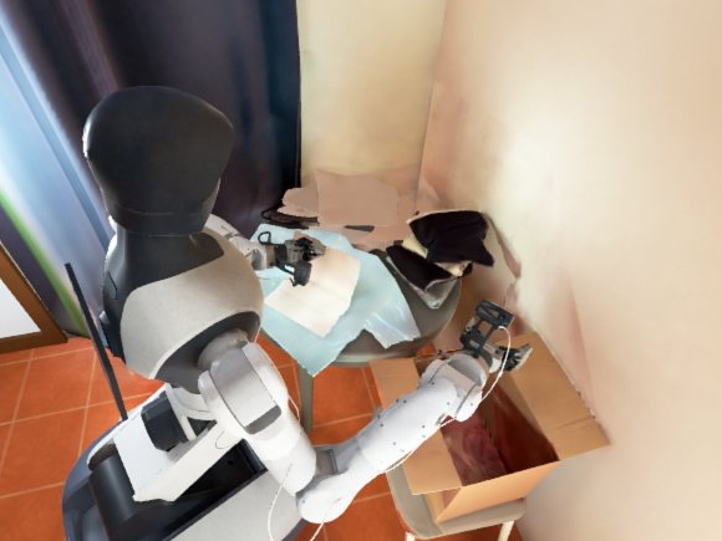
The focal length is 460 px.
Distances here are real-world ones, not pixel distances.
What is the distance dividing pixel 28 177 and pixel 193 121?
1.175m

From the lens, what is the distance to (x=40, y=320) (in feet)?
6.180

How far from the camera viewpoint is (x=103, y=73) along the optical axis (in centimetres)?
120.9

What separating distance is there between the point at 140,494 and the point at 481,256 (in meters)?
1.089

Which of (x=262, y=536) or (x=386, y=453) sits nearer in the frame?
(x=386, y=453)

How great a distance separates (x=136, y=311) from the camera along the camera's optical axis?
726 mm

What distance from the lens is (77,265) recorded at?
5.593 feet

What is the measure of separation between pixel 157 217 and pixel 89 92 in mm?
927

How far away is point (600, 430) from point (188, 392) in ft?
3.067

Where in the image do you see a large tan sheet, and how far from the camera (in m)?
(341, 192), 1.701 m

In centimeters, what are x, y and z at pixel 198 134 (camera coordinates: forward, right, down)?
(61.3, -22.5, -18.7)

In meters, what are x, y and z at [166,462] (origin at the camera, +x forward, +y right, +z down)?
(1.143, -0.498, 0.487)

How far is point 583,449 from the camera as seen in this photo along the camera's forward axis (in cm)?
109.0

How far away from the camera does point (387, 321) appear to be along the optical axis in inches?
52.40

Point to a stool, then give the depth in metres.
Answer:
(408, 504), 1.260 metres

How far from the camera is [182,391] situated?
1.036m

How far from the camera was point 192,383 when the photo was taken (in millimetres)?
911

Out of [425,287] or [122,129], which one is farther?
[425,287]

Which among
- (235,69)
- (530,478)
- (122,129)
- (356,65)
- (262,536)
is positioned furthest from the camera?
(356,65)

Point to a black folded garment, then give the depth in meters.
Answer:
(417, 269), 1.378 meters
